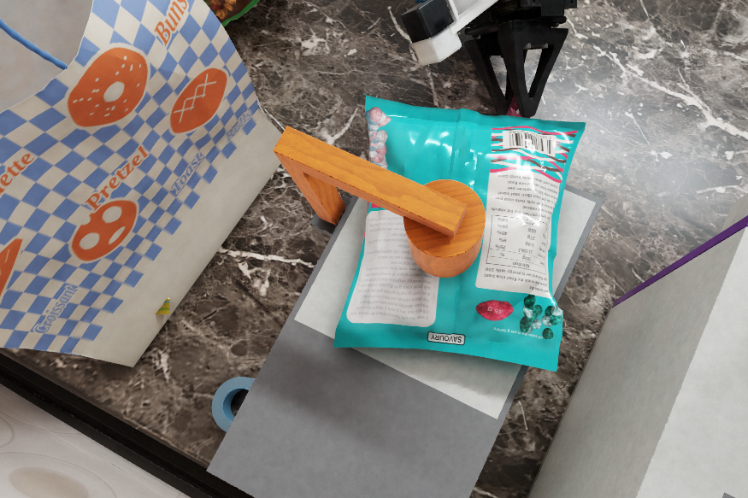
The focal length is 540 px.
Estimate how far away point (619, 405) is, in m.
0.352
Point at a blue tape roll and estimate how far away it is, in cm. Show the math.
Pixel: (220, 402)
Opposite edges: (216, 421), (240, 376)
Apparent size = sqrt((240 - 216)^2 + (421 - 376)^2) = 51 px
Actual size ≈ 4.7 cm
Distance = focal length * actual size / apparent size = 540 * 4.7 / 51 = 49.8 cm
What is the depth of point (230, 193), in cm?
53.1
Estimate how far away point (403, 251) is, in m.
0.286
